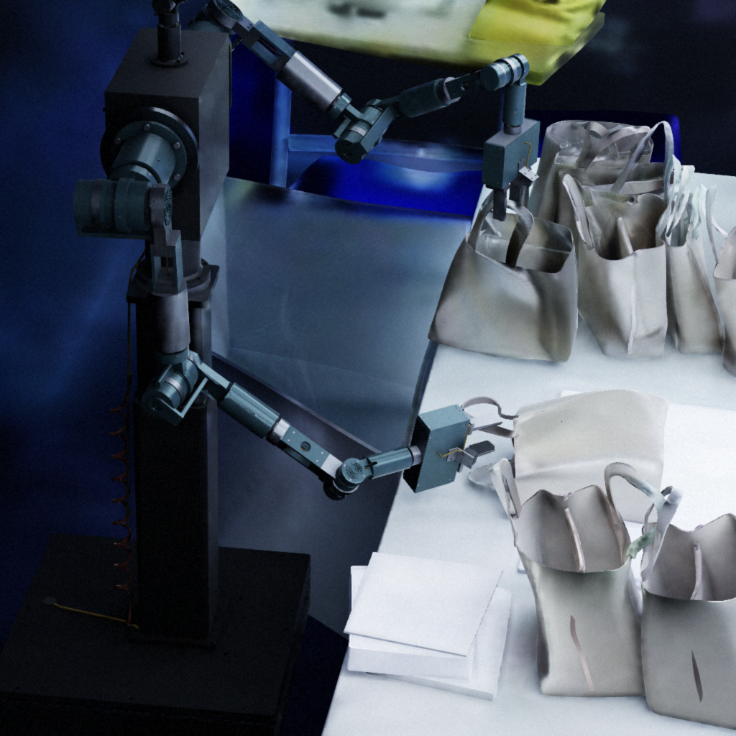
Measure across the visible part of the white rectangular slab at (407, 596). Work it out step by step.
True size ≈ 20.8 cm
Endpoints: (360, 587), (484, 612)
Size in the image = √((484 − 360)² + (612 − 587)²) = 126 px
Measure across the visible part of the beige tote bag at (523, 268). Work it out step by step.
True size ≈ 29.3 cm
Endpoints: (495, 357), (539, 218)
Size in the image = √((539 − 495)² + (357 − 218)²) = 146 px
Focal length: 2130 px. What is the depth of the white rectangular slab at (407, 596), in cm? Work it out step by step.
Depth = focal length × true size / size in the image = 2130 × 20.8 / 126 = 351.6 cm
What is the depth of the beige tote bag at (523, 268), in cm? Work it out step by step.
Depth = focal length × true size / size in the image = 2130 × 29.3 / 146 = 427.5 cm
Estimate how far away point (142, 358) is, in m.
3.921
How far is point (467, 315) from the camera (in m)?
4.246
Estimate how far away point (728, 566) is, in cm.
337.1
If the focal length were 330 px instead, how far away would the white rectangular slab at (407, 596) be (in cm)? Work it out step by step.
Depth = focal length × true size / size in the image = 330 × 20.8 / 126 = 54.5 cm
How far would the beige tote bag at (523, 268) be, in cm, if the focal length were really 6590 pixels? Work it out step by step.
Depth = focal length × true size / size in the image = 6590 × 29.3 / 146 = 1322.5 cm
